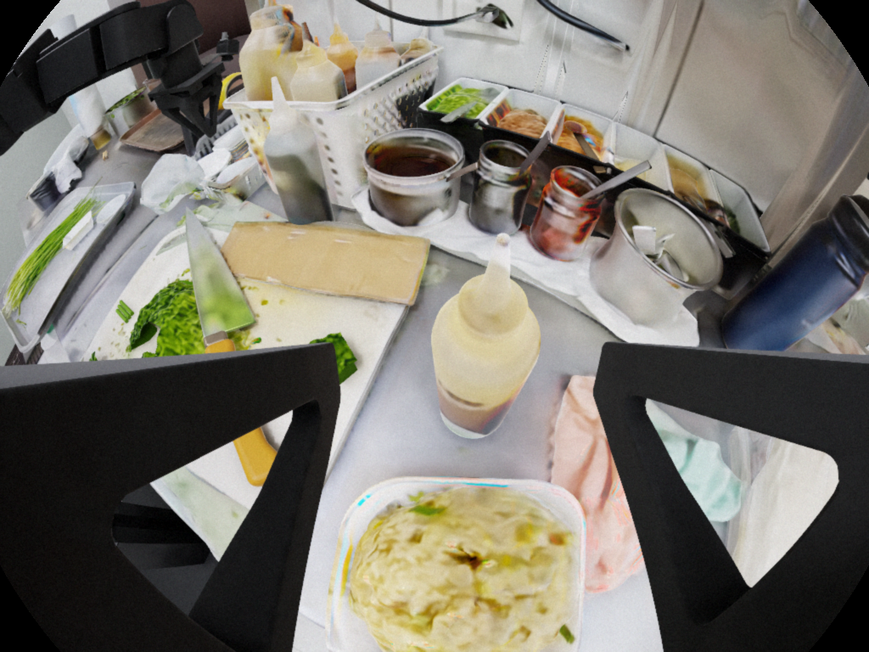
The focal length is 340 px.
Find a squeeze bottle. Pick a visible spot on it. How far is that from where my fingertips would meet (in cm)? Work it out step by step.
Where the fingertips would meet: at (473, 371), depth ~ 7.5 cm
Squeeze bottle: at (466, 340), depth ~ 13.8 cm
Forward = object depth - fingertip depth = 13.8 - 7.5 = 6.3 cm
Right of the fingertips ~ 0.4 cm
Down from the fingertips ~ -0.4 cm
Straight-line distance = sqrt(forward**2 + right**2 + down**2) = sqrt(6.3**2 + 0.4**2 + (-0.4)**2) = 6.3 cm
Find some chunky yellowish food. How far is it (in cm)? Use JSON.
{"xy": [456, 588], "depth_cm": 14.5}
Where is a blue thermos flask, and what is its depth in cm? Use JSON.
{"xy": [776, 317], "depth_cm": 21.5}
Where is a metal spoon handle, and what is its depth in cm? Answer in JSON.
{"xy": [630, 171], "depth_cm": 25.4}
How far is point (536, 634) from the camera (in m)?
0.134
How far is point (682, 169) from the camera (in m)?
0.343
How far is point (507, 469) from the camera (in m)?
0.239
